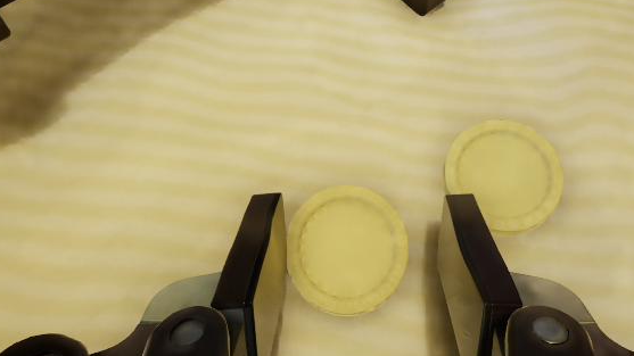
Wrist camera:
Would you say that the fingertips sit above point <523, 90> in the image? no
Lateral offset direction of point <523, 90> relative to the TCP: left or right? right
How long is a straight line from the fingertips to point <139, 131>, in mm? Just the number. 72
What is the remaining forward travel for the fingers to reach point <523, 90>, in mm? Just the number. 43
